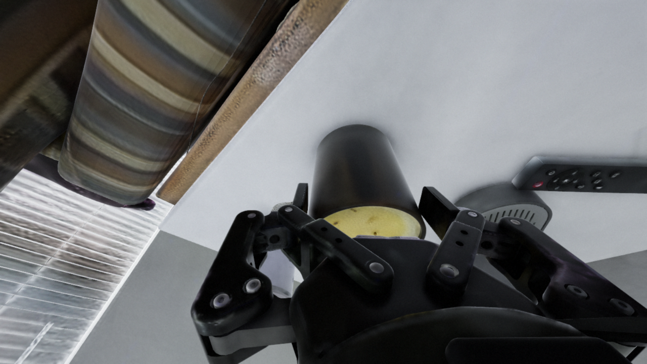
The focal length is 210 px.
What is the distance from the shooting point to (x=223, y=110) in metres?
0.233

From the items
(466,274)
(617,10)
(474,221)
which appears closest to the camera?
(466,274)

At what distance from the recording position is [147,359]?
52.0cm

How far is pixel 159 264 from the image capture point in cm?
62.8

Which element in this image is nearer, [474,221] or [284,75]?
[474,221]

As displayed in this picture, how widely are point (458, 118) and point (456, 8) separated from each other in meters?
0.088

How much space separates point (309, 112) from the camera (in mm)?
195

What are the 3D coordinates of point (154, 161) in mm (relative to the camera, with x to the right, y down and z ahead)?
(-247, -31, 306)

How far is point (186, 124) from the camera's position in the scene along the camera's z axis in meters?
0.274

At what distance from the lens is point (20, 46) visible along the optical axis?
8.34 inches

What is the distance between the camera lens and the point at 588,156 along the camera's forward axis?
223 mm

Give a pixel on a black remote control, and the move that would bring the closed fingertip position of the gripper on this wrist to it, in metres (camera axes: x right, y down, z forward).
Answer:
[611,177], offset (0.275, -0.009, 0.051)

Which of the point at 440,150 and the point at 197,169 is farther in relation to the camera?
the point at 197,169

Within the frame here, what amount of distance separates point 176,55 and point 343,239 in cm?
24.8

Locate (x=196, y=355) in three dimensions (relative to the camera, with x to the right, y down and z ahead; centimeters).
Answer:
(-35.8, 49.1, 58.9)

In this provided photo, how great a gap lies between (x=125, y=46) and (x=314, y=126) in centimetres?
20.1

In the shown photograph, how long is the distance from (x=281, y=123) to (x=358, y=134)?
7.6 centimetres

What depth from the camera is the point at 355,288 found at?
71 mm
